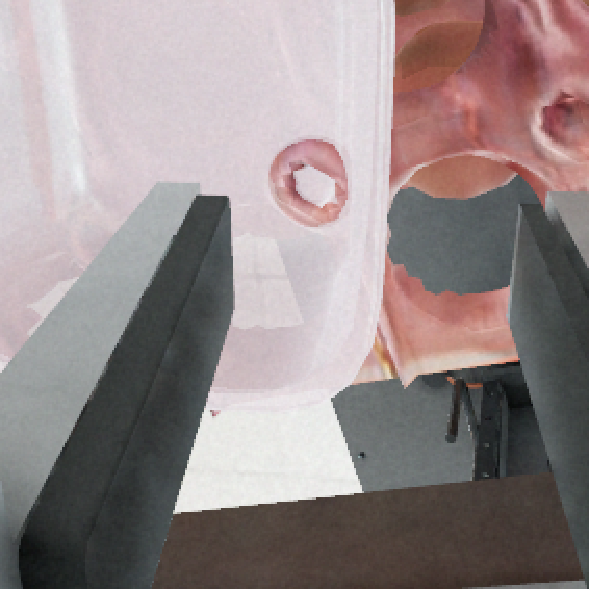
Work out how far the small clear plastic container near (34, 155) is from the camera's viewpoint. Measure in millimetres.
155 mm
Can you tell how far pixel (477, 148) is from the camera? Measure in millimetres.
157 mm
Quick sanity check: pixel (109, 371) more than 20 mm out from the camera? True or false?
true
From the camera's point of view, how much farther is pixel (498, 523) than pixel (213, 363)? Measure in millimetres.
196 mm
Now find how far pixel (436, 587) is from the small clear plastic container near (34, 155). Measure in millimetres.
174 mm
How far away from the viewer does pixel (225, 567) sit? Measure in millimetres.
293 mm
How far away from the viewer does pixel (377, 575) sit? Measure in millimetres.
265 mm
